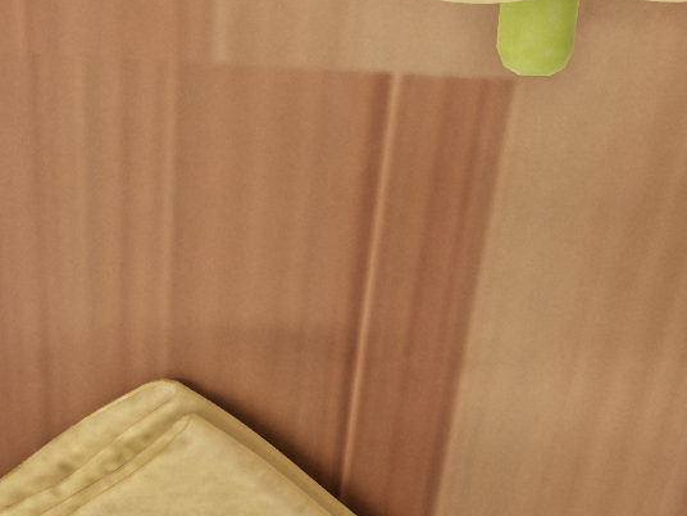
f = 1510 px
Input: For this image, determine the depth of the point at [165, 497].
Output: 176 millimeters
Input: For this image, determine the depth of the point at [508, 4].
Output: 117 millimeters
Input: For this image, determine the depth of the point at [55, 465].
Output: 181 millimeters
